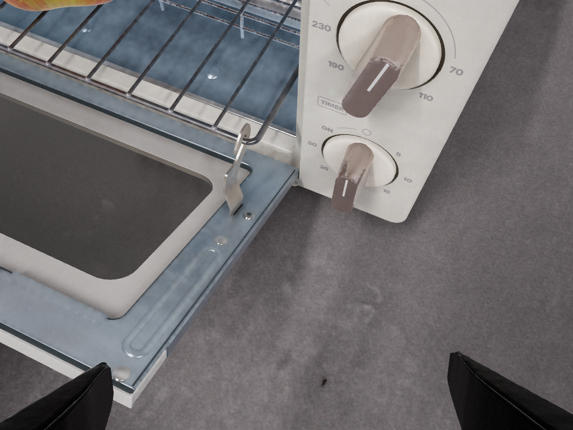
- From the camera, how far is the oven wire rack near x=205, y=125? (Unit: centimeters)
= 23.2
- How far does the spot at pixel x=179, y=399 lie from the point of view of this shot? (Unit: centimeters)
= 26.7
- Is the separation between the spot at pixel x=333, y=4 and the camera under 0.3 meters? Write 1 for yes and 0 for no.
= 1
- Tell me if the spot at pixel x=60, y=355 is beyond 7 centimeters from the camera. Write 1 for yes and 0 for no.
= 1
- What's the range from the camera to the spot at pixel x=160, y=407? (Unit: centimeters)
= 26.6
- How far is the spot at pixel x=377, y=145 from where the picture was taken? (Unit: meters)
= 0.230
